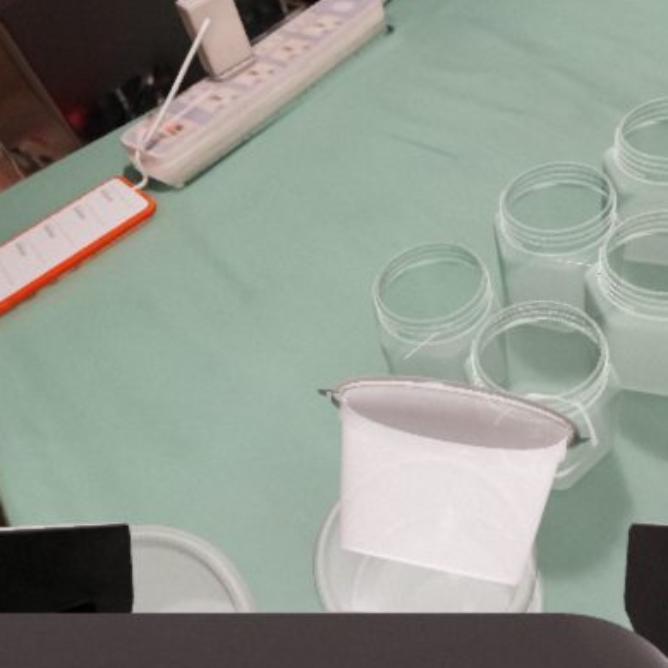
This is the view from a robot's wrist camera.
The white plastic container near (461, 481) — depth? (in inches) Leave out the unit. Answer: 6.4
From the white plastic container near (461, 481), how far is the clear jar near (656, 279)? (in inches) Leave out the unit. Answer: 8.8
Depth reading at the point at (2, 493)? (in inches) Leave out the unit. Answer: 15.2
Give me the range from the camera to the clear jar near (656, 279). (in inches) Leave out the unit. Answer: 13.0
Estimate how far from the lens the white power strip near (193, 143) is. (in inches) Leave out the unit. Answer: 20.9
Find the distance between the point at (285, 177) and the camera. (in inches) Leave out the unit. Answer: 20.1
Is the camera more than 30 inches away from the point at (459, 189)? Answer: no
Range to the point at (23, 534)? (in inches) Leave out the unit. Answer: 2.8
